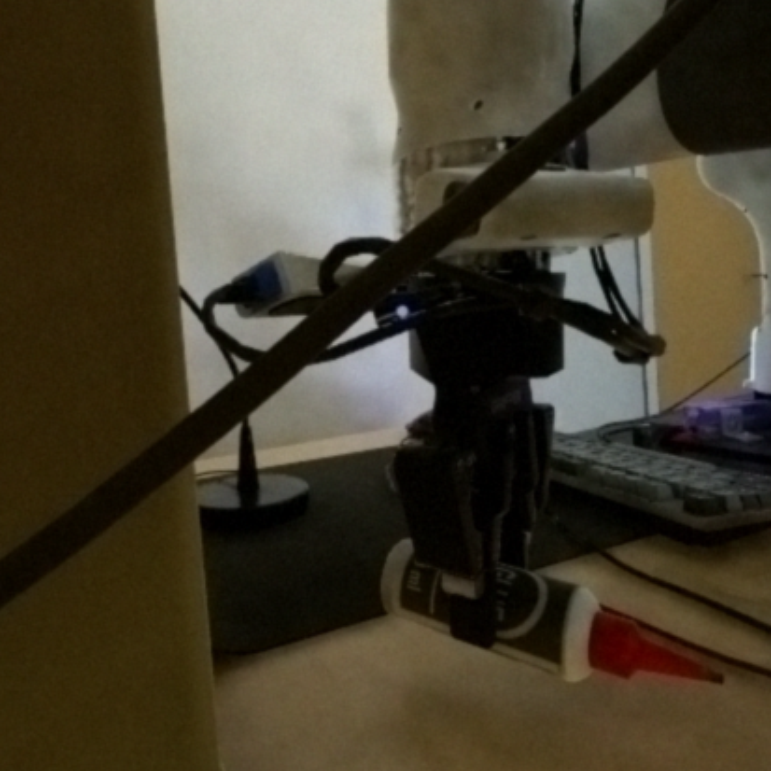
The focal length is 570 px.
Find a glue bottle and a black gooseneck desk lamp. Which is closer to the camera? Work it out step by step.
Glue bottle: pixel (553, 646), depth ≈ 25.2 cm
Black gooseneck desk lamp: pixel (288, 501), depth ≈ 53.0 cm
Comparison: 25.2 < 53.0
Answer: glue bottle
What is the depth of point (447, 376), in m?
0.26
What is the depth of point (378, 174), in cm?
132.7
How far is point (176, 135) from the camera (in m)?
1.13
